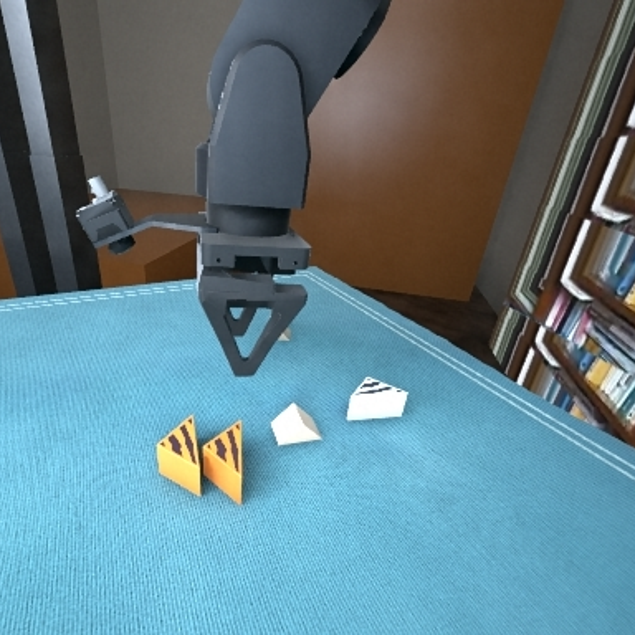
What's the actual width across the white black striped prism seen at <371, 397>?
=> 1.4in wide.
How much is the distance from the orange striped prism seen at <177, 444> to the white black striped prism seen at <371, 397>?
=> ~7.0in
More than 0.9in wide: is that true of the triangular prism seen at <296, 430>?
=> Yes.
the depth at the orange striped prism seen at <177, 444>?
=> Close to 10.8in.
